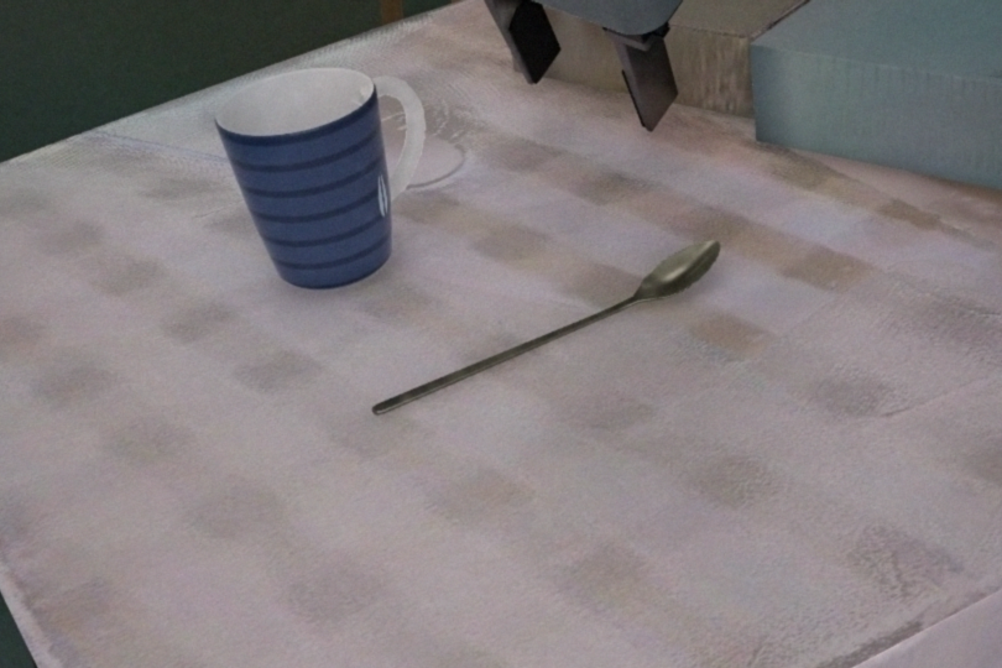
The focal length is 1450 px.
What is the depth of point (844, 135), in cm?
77.0
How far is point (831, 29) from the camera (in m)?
0.780
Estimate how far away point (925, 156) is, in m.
0.746
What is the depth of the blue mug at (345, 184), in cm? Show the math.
True span ~ 10.9 cm
Opposite edges: (301, 70), (378, 270)
Span in pixels = sqrt((378 - 301)**2 + (270 - 70)**2) = 214 px
Depth = focal length * true span / span in pixels = 1450 * 10.9 / 214 = 73.9 cm
